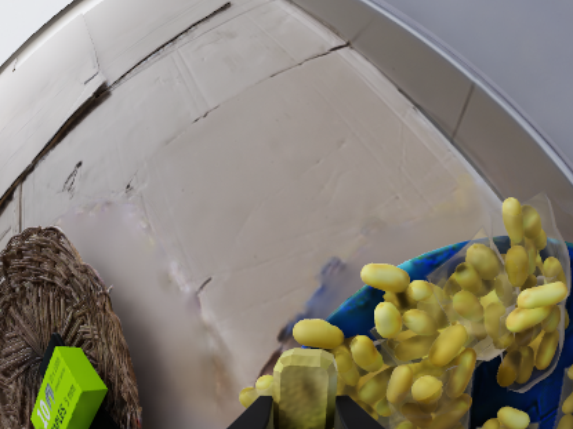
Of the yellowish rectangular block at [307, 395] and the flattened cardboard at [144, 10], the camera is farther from the flattened cardboard.
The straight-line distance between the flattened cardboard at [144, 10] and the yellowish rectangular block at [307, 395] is 86.7 cm.
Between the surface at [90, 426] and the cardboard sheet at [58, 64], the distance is 85.9 cm.
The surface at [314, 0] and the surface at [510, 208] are 45.0 cm apart.
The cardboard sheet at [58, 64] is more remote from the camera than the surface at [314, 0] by 20.4 cm.
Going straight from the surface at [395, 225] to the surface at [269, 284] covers 14.1 cm.
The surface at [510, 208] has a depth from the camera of 15.7 cm.
